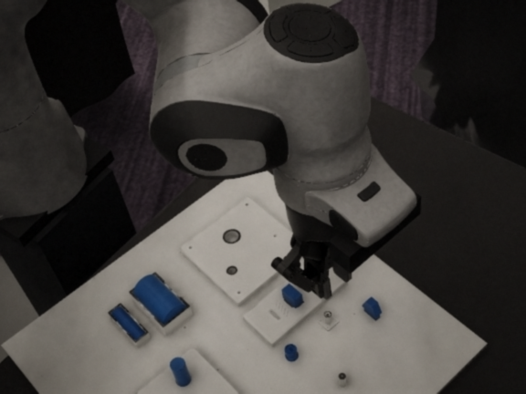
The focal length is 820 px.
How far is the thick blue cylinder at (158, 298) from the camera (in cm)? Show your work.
True size ≈ 5.9 cm
Edges: (139, 280), (175, 315)
Size in the image = √((175 − 139)² + (315 − 280)²) = 50 px
Depth = focal length × true size / size in the image = 820 × 5.9 / 50 = 96.8 cm
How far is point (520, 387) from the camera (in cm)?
85.6
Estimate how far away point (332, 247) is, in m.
0.707
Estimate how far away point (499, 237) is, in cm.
97.5
